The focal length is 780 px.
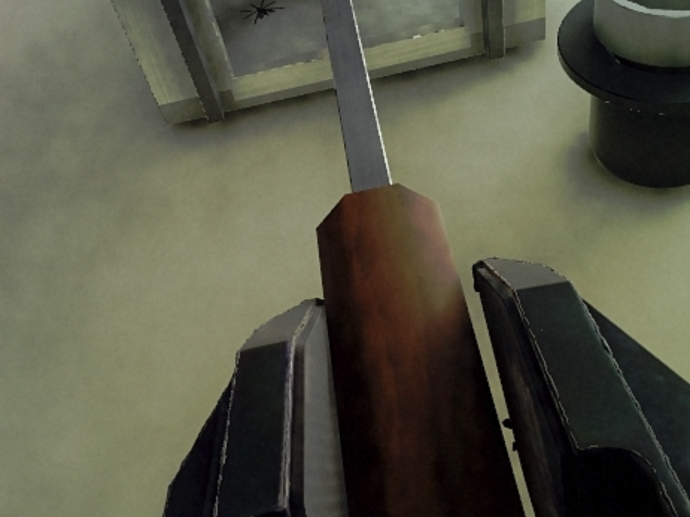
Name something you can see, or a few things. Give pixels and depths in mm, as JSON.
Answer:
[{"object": "black container", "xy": [659, 139], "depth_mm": 173}, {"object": "fork", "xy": [404, 385], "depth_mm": 95}]

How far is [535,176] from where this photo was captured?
19.7cm

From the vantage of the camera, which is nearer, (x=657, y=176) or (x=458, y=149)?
(x=657, y=176)

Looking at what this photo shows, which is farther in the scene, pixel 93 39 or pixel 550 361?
pixel 93 39

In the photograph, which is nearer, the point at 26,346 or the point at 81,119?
the point at 26,346

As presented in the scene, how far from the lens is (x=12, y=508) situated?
0.162m

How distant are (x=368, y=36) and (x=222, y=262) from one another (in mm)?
86

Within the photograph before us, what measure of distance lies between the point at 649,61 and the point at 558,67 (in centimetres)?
6.4

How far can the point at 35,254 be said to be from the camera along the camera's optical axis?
0.213m

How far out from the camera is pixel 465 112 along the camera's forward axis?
218mm

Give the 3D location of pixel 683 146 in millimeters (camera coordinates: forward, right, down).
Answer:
(174, 76, -25)

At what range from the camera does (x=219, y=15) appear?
10.14 inches

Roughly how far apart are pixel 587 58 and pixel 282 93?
95 millimetres

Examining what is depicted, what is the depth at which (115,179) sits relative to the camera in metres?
0.228

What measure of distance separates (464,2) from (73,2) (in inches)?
6.61

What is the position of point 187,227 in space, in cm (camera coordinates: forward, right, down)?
(20.8, -4.2, -0.8)

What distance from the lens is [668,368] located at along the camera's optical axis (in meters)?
0.077

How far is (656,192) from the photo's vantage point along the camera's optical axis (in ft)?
0.610
